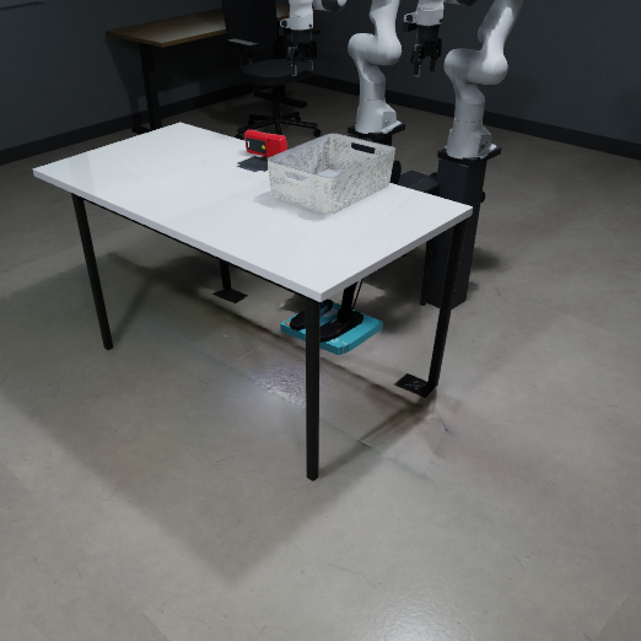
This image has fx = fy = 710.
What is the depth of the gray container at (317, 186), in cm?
248.5
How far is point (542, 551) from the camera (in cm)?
214.6
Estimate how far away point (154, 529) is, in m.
2.281
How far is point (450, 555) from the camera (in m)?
2.149
